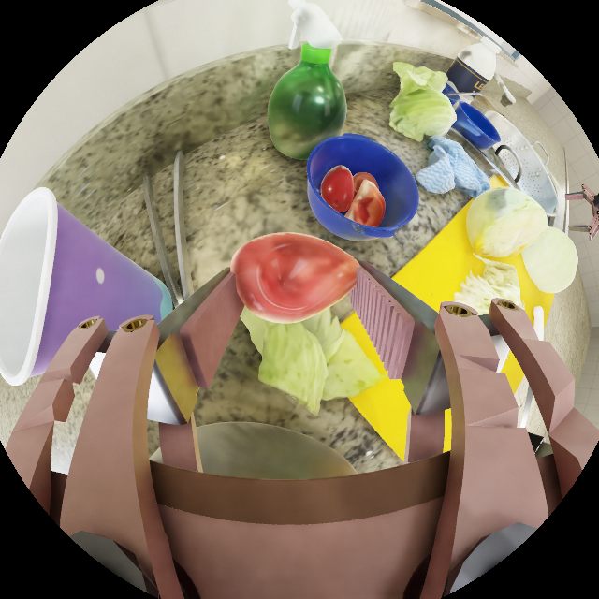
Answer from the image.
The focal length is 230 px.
Question: Based on this wrist cam shot, is the green spray bottle at x=314, y=101 left of where the TCP is now? Yes or no?
Answer: no

Question: Advance the TCP 8.1 cm along its approach direction: would it remain short of the green spray bottle at x=314, y=101? Yes or no?
Answer: yes

